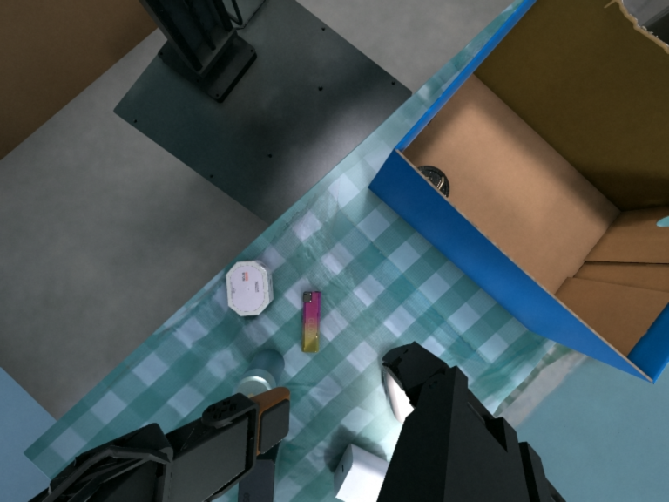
The white octagonal container located at (244, 278) and the teal cylinder located at (273, 358) sit about 0.106 m from each other.
The range from the camera to point (516, 86) is 0.262 m.
Measured from the camera, the teal cylinder located at (273, 358) is 0.249 m away.
